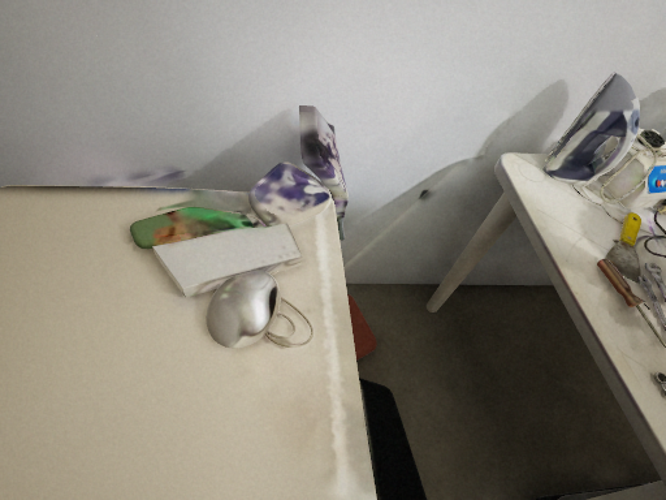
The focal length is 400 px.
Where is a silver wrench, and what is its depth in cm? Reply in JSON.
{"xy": [649, 289], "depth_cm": 78.5}
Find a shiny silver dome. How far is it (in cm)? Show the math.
Pixel: (229, 323)
Opposite edges: (213, 339), (274, 278)
Size in the image = sqrt((274 - 213)^2 + (339 - 278)^2) = 86 px
Actual size: about 14.4 cm
Depth = focal length * actual size / size in the image = 400 * 14.4 / 86 = 67.0 cm
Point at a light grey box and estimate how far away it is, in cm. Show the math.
Pixel: (277, 245)
Opposite edges: (167, 272), (297, 245)
Size in the image = sqrt((297 - 167)^2 + (272 - 245)^2) = 133 px
Actual size: about 22.7 cm
Depth = focal length * actual size / size in the image = 400 * 22.7 / 133 = 68.3 cm
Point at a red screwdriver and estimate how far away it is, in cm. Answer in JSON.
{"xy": [609, 272], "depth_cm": 78.1}
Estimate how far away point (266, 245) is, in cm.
72.8
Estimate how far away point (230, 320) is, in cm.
62.4
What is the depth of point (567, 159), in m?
0.931
